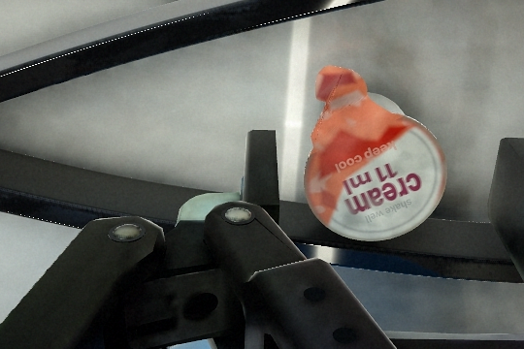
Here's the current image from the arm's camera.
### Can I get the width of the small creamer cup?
The small creamer cup is approximately 3.3 cm in width.

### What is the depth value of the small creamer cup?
As far as I can tell, the small creamer cup is 17.2 cm from the camera.

